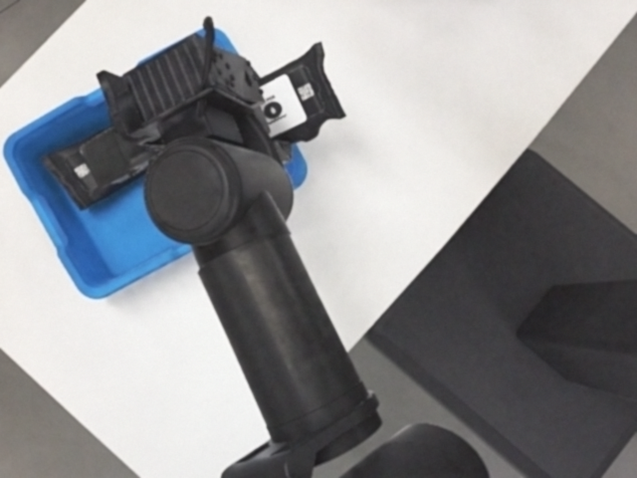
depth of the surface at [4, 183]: 827 millimeters
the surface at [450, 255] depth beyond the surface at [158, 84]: 881 millimeters
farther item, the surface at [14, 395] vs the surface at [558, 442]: the surface at [14, 395]
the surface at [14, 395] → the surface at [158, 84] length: 1376 millimeters
